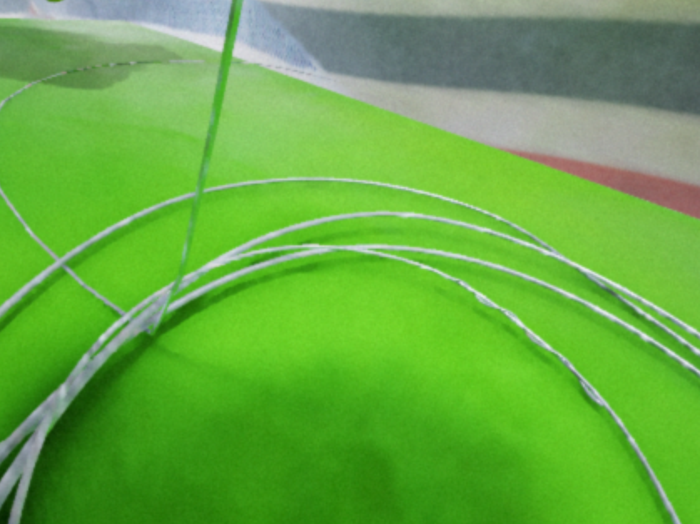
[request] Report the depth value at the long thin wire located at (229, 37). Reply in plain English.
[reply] The camera depth at the long thin wire located at (229, 37) is 42 mm.
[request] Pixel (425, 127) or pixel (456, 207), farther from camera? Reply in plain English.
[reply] Looking at pixel (425, 127) and pixel (456, 207), the one further back is pixel (425, 127).
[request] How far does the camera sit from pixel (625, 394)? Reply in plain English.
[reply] The distance between the camera and pixel (625, 394) comes out to 122 mm.
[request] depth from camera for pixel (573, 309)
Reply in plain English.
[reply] The camera sees pixel (573, 309) at a depth of 153 mm.
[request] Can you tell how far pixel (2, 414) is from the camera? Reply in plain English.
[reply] The depth of pixel (2, 414) is 84 mm.
